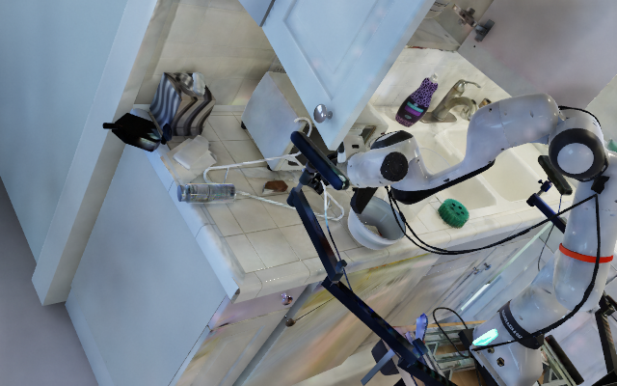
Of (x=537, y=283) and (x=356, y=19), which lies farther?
(x=537, y=283)

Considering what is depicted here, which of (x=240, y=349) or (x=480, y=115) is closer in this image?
(x=480, y=115)

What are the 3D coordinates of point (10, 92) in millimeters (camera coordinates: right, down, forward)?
(-1122, -379, 2323)

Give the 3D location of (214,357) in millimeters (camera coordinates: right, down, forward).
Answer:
(-259, 452, 1700)

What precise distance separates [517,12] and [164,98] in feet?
3.217

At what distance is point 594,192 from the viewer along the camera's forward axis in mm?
1332

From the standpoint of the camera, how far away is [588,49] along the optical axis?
1.595 m

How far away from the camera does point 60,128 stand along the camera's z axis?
2017 millimetres

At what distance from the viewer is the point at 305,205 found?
4.578 ft

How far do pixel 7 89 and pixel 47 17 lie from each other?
478 mm

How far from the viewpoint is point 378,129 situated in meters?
1.863

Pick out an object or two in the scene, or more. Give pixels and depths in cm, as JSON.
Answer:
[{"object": "clear jar", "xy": [217, 195], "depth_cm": 154.9}, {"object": "folded paper", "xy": [200, 159], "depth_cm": 166.6}, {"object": "base cabinet door", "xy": [228, 353], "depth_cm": 172.7}, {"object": "dish soap", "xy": [416, 106], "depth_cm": 233.7}]

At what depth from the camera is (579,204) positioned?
1321 millimetres

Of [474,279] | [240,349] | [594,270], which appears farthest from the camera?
[474,279]

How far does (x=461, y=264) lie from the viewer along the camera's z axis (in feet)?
7.949

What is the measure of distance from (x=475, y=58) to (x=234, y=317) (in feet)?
3.238

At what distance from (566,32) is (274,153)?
33.06 inches

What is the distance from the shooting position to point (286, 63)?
1210mm
